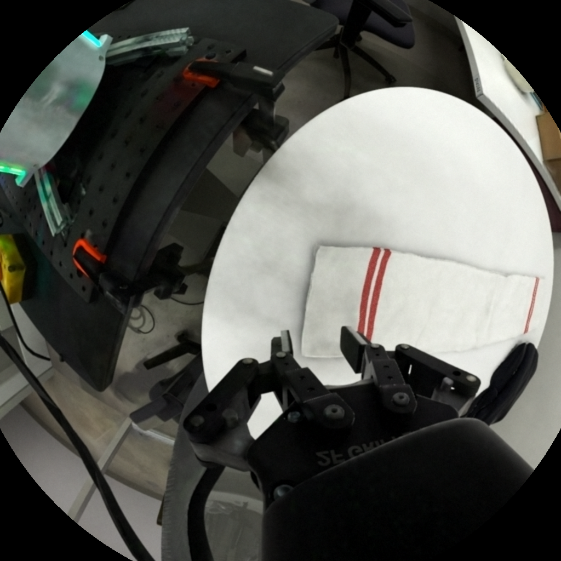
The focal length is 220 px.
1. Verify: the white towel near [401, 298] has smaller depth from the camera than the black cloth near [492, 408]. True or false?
true
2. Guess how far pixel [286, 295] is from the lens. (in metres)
~0.246 m
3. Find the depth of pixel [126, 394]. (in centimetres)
~113.6 cm
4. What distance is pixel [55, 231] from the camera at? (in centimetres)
~13.3 cm
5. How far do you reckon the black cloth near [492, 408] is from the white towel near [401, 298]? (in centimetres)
~47.9 cm
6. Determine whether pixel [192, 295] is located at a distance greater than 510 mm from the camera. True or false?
true
